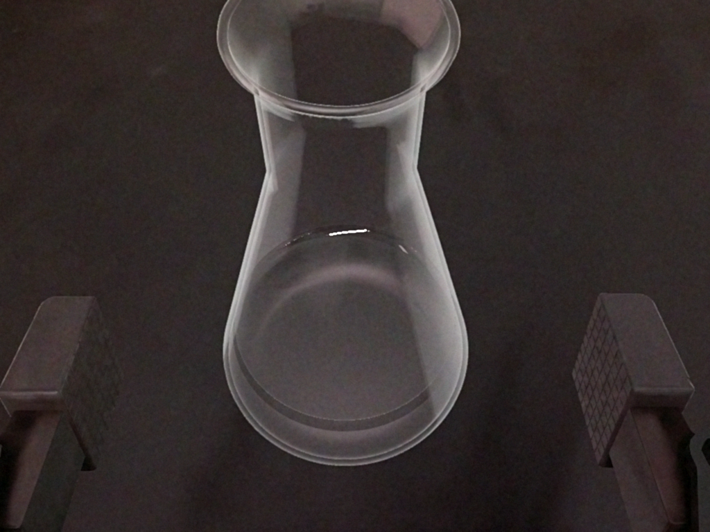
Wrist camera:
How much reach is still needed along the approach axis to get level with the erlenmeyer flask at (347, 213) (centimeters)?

5.1 cm

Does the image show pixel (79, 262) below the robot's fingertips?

no

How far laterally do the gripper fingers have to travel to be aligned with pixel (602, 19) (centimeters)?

12.7 cm right

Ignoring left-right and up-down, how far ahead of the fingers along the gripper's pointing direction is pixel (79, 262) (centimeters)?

13.8 cm

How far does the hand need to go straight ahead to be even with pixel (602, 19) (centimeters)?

27.9 cm

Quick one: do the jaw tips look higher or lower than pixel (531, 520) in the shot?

higher

